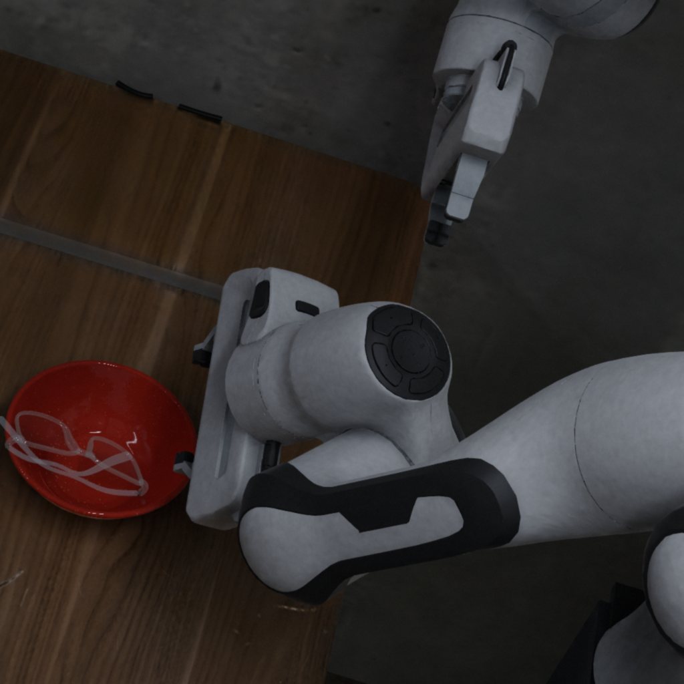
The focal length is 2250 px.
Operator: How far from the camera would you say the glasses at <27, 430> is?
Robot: 1.84 m
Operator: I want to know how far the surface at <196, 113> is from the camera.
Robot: 2.23 m
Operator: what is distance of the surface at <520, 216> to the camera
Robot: 2.26 m
